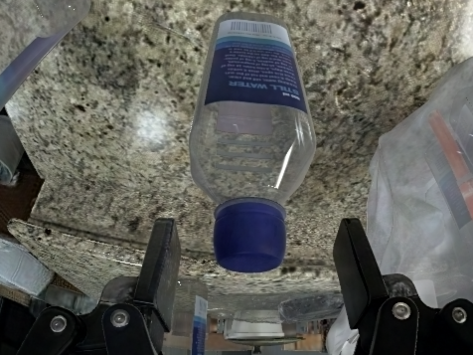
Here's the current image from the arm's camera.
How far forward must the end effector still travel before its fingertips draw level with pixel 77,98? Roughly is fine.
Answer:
18 cm.
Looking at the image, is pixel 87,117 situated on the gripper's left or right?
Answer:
The answer is left.
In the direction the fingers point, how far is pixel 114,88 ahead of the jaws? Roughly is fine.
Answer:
Something like 18 cm.
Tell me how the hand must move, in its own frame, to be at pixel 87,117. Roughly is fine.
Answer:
Measured from the fingertips in gripper coordinates, pixel 87,117 lies 18 cm to the left, 3 cm down and 19 cm forward.
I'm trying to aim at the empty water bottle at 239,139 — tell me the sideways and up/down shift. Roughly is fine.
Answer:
The move is 1 cm to the left and 3 cm up.
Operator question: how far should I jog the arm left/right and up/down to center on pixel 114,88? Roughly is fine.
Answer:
Roughly 14 cm to the left and 1 cm up.
